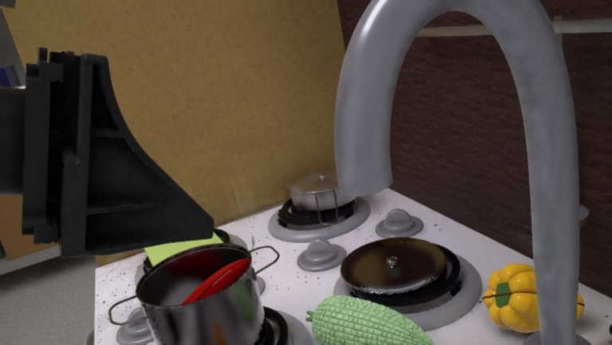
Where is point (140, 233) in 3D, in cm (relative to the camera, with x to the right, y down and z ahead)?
(-9.2, 3.4, 27.8)

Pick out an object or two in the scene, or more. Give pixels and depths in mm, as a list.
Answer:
- knob (319,254): 516 mm
- metal cookware (322,175): 610 mm
- dark pot lid (417,263): 435 mm
- silver pot (320,204): 580 mm

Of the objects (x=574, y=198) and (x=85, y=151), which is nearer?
(x=574, y=198)

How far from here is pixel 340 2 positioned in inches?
25.16

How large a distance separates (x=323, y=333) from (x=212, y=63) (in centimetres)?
37.2

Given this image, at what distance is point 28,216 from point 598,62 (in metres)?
0.353

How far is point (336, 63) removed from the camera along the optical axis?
26.31 inches

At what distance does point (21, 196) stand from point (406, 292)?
1712 millimetres

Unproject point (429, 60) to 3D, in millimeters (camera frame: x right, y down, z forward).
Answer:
(124, -113, 502)

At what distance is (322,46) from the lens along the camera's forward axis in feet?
2.150

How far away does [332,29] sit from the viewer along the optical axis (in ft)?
2.149

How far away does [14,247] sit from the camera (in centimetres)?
176.3

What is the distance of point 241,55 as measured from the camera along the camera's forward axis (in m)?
0.618

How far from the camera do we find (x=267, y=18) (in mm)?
620

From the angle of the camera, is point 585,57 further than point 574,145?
Yes

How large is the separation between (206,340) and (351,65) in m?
0.243

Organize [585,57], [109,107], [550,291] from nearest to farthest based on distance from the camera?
[550,291]
[109,107]
[585,57]

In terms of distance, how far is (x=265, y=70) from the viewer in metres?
0.634
